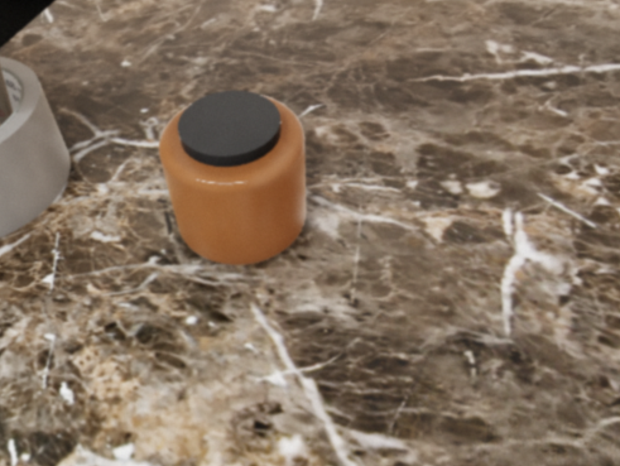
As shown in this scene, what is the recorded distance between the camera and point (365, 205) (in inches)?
11.67

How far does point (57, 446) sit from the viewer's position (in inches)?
8.62

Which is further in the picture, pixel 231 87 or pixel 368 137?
pixel 231 87

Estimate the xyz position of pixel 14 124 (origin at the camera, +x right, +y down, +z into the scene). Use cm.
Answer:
(-13.9, -5.1, 26.2)

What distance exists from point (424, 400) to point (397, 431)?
17 mm

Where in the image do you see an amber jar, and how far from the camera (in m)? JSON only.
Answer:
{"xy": [229, 210], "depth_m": 0.239}

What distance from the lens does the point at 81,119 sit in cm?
34.4

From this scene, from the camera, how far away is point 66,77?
373 millimetres

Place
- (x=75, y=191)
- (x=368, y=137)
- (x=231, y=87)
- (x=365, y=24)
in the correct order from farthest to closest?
(x=365, y=24)
(x=231, y=87)
(x=368, y=137)
(x=75, y=191)

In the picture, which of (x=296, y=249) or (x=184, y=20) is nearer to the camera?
(x=296, y=249)

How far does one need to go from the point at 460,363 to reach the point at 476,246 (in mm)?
62

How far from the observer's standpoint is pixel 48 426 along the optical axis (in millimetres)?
224

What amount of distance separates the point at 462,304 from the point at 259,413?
0.322 ft

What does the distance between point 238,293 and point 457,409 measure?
4.00 inches

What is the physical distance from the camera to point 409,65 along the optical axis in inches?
14.76

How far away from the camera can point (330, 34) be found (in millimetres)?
400

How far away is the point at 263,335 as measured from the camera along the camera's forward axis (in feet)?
0.82

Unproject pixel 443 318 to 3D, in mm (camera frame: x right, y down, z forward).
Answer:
(56, 36, 254)
